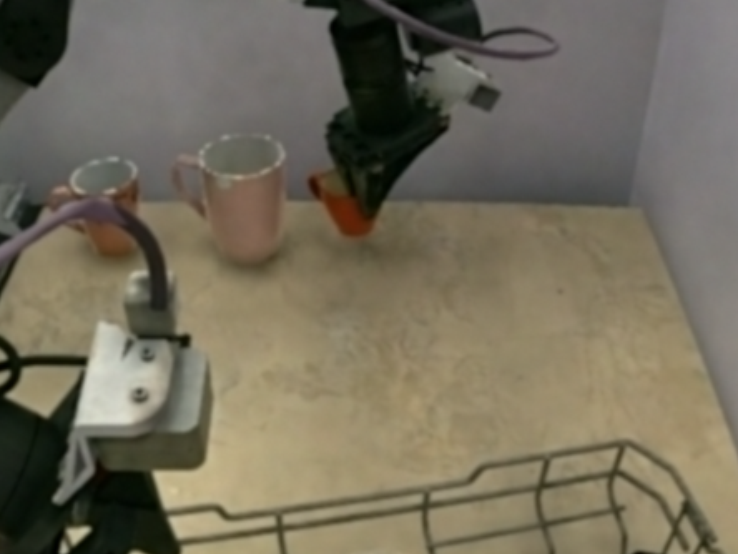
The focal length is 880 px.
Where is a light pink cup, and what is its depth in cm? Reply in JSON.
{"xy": [238, 172], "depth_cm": 88.0}
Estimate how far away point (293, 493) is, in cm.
68.1
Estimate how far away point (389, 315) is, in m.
0.84
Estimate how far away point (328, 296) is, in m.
0.85
